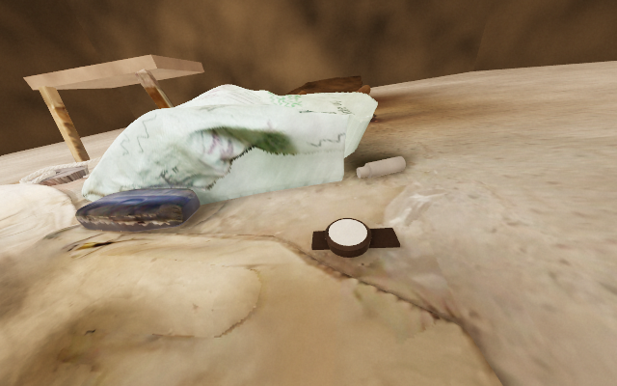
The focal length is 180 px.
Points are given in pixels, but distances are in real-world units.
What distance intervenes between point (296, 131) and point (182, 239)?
0.664 feet

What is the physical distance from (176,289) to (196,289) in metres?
0.016

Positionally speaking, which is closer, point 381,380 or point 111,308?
point 381,380

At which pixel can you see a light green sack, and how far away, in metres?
(252, 124), 0.264 metres

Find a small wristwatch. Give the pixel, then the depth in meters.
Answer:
(352, 245), 0.157 meters

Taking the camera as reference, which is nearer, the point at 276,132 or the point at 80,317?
the point at 80,317

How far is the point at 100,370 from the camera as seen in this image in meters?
0.105

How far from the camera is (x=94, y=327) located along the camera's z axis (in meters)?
0.125

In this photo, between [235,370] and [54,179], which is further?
[54,179]

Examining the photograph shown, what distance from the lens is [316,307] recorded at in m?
0.122

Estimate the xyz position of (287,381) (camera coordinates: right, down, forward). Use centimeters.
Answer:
(-1.1, 9.7, 9.3)

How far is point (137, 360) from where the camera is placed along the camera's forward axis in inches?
4.29

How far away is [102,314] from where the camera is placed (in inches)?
5.18

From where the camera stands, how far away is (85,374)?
10.4 centimetres

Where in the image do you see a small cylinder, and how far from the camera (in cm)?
(394, 166), 27.1 cm

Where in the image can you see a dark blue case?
[135, 206]

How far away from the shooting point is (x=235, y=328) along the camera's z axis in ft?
0.380

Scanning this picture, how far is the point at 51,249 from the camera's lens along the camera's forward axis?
220 mm

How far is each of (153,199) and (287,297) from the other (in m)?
0.226

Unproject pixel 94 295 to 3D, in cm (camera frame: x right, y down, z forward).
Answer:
(-17.2, 8.3, 14.6)

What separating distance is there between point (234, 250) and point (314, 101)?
0.358 meters
